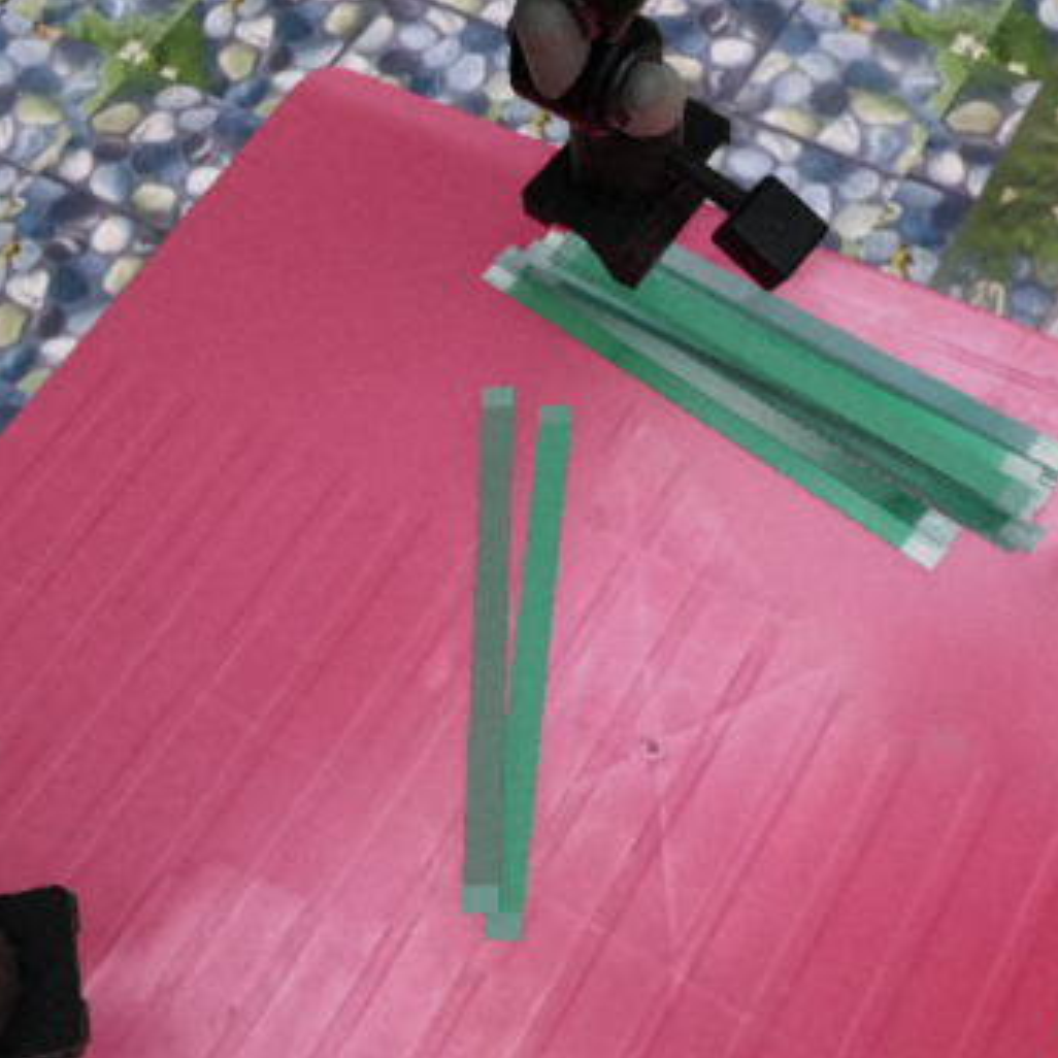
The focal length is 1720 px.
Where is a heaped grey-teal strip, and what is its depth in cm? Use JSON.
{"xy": [808, 323], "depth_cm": 95.8}
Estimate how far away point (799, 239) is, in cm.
84.0
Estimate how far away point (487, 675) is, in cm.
87.1
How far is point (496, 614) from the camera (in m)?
0.889
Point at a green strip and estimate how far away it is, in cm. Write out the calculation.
Pixel: (836, 391)
Edge pixels: (562, 244), (1026, 503)
Span in pixels = sqrt((1026 - 562)**2 + (503 - 244)**2) = 531 px
True span ~ 29.5 cm
Depth = focal length * true span / span in pixels = 1720 * 29.5 / 531 = 95.6 cm
